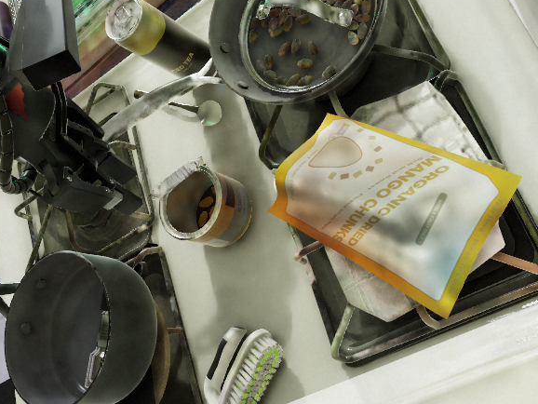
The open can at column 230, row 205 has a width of 11 cm.
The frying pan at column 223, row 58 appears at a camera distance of 71 cm.
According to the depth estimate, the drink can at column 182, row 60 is 75 cm from the camera.
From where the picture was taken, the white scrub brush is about 65 cm away.
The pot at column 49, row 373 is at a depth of 73 cm.
